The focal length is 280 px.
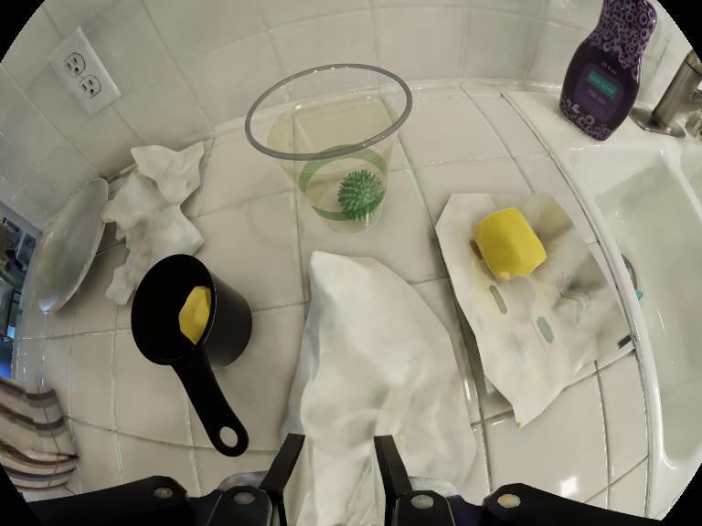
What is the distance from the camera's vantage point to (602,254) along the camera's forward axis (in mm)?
186

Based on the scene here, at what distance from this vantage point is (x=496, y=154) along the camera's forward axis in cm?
24.4

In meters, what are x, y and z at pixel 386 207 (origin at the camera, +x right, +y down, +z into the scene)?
(0.030, -0.047, 0.231)

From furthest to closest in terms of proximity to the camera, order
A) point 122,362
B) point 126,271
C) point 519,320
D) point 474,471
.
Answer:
point 126,271 > point 122,362 > point 519,320 > point 474,471

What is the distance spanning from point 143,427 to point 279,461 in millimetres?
223

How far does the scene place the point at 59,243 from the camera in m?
0.279

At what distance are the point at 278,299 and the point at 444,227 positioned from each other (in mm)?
140

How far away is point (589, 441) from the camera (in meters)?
0.128

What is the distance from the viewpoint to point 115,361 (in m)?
0.203

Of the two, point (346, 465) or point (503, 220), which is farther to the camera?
point (503, 220)

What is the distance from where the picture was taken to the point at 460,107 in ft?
0.917

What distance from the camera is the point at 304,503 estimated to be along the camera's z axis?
13.5cm

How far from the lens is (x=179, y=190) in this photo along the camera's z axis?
10.05 inches

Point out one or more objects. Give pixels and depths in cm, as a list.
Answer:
- purple dish soap bottle (594,104): 20.7 cm
- black measuring cup (162,335): 17.4 cm
- off-white wrapper (522,362): 15.8 cm
- large plate (77,257): 26.3 cm
- crumpled white paper (155,202): 25.3 cm
- clear cup (345,110): 18.0 cm

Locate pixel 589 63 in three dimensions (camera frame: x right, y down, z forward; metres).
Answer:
(0.278, -0.233, 0.177)

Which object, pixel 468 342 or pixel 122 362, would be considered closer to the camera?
pixel 468 342

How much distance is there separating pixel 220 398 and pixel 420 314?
13.8cm

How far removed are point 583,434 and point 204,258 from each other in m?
0.360
